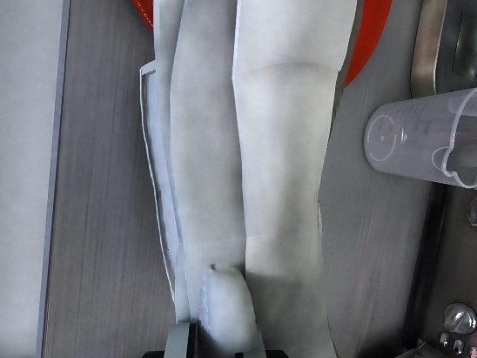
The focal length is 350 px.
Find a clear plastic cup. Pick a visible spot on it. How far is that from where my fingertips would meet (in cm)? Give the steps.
Where the fingertips would meet: at (216, 354), depth ≈ 9.0 cm
Clear plastic cup: at (436, 126), depth ≈ 27.5 cm
Forward = object depth - fingertip depth = 27.5 - 9.0 = 18.5 cm
Right of the fingertips ≈ 17.6 cm
Down from the fingertips ≈ -10.1 cm
Straight-line distance = sqrt(forward^2 + right^2 + down^2) = sqrt(18.5^2 + 17.6^2 + (-10.1)^2) = 27.5 cm
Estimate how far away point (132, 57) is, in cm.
21.9
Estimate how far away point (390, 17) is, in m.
0.336
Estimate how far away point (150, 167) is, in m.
0.208
